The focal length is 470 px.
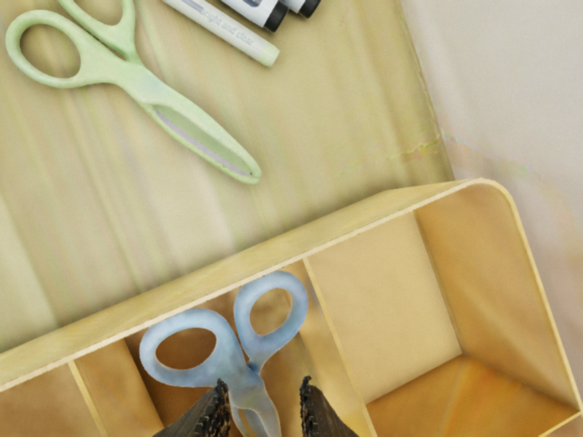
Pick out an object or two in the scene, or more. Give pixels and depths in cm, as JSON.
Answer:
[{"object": "green scissors", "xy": [205, 130], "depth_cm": 22.2}, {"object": "blue scissors", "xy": [245, 378], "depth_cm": 18.3}, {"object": "green highlighter pen", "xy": [262, 48], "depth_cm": 22.5}]

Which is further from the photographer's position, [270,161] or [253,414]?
[270,161]

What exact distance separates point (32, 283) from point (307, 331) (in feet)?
0.423

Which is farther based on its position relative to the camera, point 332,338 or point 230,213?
point 230,213

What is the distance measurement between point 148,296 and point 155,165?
0.208 feet

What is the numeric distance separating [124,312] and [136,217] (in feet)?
0.182

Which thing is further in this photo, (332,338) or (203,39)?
(203,39)

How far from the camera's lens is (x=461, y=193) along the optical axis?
0.670ft

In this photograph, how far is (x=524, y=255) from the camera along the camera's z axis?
7.29 inches

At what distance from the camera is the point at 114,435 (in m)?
0.154

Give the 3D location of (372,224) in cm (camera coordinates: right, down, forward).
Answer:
(2.9, 0.2, 16.8)

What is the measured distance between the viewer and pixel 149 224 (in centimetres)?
22.6

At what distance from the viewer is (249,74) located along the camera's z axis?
0.771 feet

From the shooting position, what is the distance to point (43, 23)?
208 millimetres

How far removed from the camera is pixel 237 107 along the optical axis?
23.4 centimetres

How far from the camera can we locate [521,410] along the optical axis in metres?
0.204

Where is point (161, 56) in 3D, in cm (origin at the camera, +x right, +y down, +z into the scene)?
(-6.3, -7.8, 22.4)

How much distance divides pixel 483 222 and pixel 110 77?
17.8 cm
